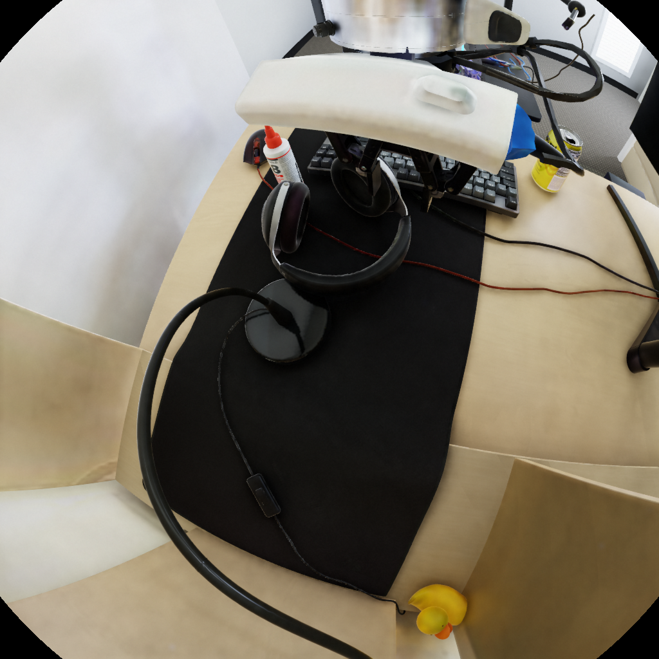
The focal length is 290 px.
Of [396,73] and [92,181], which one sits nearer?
[396,73]

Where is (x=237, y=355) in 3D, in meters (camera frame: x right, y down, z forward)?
(-0.130, 0.037, 0.400)

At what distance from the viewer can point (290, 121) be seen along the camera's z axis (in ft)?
0.390

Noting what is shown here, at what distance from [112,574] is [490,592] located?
400mm

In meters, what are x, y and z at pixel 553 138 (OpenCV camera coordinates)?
(0.357, -0.305, 0.296)

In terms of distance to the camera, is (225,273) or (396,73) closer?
(396,73)

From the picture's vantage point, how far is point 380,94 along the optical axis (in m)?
0.094

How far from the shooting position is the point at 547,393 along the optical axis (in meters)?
0.314

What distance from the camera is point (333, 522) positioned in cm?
30.6

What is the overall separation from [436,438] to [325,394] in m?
0.147

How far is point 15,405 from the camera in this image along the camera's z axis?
0.201 m

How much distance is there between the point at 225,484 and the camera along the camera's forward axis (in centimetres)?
34.1

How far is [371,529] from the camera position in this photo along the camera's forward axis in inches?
11.65

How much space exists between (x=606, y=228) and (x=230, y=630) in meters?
0.802

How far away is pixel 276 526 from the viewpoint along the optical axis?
31.6 cm

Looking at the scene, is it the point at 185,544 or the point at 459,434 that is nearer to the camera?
the point at 185,544

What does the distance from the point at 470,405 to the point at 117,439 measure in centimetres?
55.1
